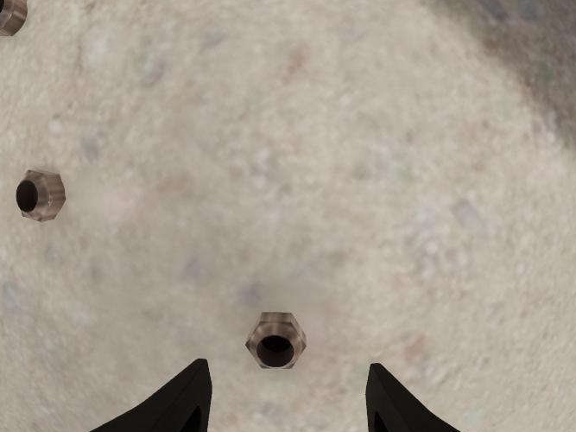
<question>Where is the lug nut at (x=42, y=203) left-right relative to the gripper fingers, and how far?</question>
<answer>Left 96 mm.</answer>
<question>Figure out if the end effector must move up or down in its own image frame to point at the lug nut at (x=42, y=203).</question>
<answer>Up.</answer>
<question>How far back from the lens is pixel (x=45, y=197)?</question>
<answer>Roughly 112 mm.</answer>
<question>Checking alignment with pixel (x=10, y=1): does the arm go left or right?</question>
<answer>Left.</answer>
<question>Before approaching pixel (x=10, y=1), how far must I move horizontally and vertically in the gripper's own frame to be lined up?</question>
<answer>Left 128 mm / up 138 mm.</answer>
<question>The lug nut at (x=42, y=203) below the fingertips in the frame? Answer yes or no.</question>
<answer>No.</answer>
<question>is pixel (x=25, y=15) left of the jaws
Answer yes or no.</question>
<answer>Yes.</answer>
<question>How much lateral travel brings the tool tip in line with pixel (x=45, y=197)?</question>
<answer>Left 95 mm.</answer>
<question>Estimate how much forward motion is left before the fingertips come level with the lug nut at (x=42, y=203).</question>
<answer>Roughly 30 mm.</answer>
